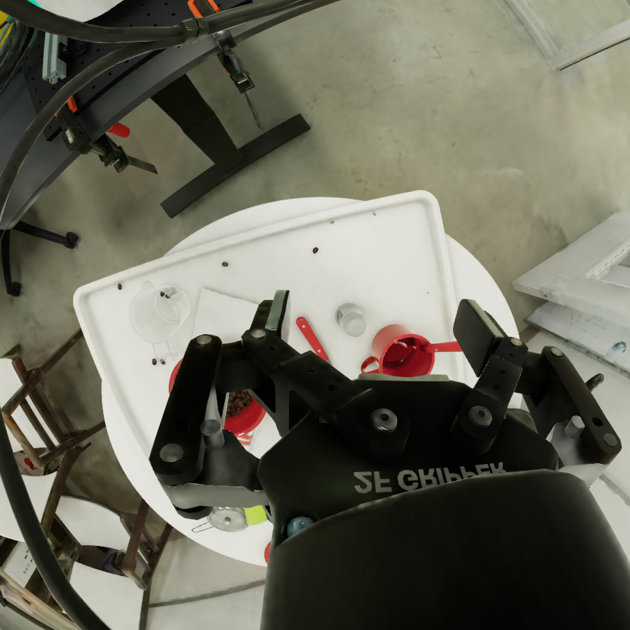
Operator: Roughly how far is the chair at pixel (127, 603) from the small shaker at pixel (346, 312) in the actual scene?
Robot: 168.0 cm
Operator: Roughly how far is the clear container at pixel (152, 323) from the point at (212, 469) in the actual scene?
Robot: 47.8 cm
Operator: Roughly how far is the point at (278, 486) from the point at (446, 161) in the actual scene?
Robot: 140.3 cm
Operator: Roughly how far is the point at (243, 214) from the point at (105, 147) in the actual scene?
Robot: 23.7 cm
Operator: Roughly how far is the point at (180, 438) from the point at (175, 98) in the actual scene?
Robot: 59.6 cm
